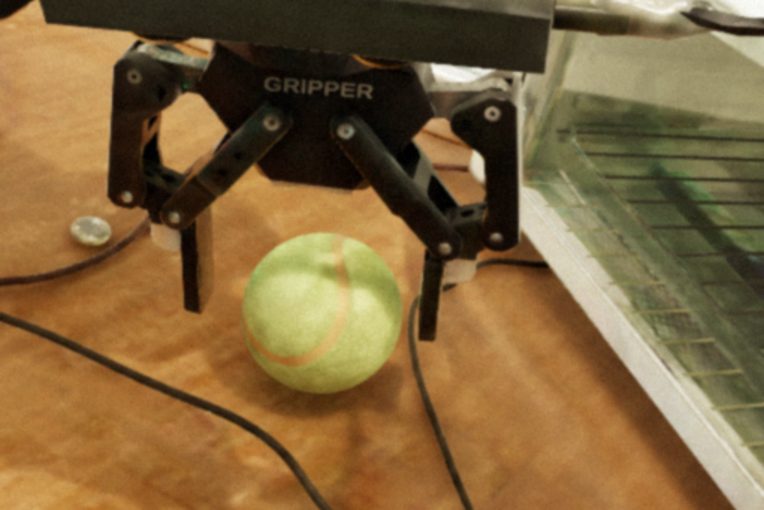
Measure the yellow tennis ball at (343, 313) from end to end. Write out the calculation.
True size ~ 6.2 cm
Opposite edges: (240, 313), (401, 313)
Size in the image = 401 - 240 = 161 px
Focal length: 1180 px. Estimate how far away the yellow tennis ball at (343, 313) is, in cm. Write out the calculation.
Depth = focal length * true size / size in the image = 1180 * 6.2 / 161 = 45.4 cm
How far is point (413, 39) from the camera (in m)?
0.299
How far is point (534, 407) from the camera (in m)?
0.510
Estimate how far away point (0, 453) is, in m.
0.410
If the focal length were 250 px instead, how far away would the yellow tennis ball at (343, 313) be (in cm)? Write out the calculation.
Depth = focal length * true size / size in the image = 250 * 6.2 / 161 = 9.6 cm
